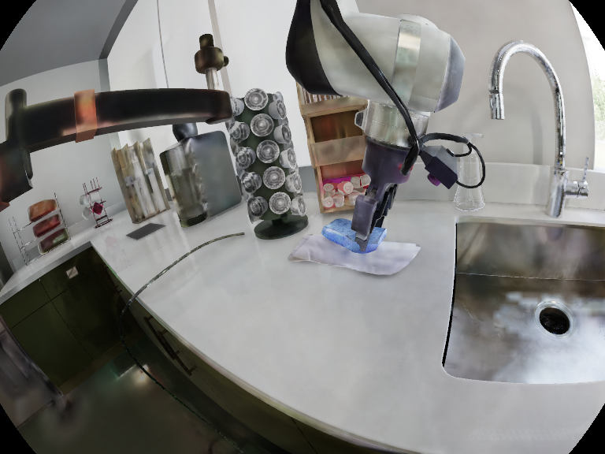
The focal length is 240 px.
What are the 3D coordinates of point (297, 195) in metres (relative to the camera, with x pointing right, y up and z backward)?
(-0.013, 0.080, -0.621)

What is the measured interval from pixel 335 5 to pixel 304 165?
0.787m

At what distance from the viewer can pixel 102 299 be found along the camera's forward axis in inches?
48.55

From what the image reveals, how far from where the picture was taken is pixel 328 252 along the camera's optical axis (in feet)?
1.485

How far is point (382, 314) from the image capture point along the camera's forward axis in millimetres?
280

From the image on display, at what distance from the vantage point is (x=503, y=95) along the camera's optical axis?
1.261ft

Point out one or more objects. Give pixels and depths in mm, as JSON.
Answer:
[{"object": "upright rectangular holder", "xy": [123, 154], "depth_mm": 1140}, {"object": "coffee pod carousel", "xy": [258, 120], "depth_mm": 473}, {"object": "faucet spout", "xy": [509, 47], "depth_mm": 230}, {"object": "blue sponge", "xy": [329, 231], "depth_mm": 419}]

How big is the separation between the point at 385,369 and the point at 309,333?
10.6cm

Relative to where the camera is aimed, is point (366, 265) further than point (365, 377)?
Yes

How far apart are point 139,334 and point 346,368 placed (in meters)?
1.962

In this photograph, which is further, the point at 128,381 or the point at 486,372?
the point at 128,381

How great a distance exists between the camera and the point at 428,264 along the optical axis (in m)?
0.350

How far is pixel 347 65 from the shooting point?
0.179 metres

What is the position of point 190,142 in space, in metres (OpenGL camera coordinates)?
(-0.407, 0.307, -0.774)

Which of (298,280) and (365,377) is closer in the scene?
(365,377)

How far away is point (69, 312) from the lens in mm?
1010

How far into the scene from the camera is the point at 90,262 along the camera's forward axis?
3.872 ft

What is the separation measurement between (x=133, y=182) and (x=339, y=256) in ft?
4.419
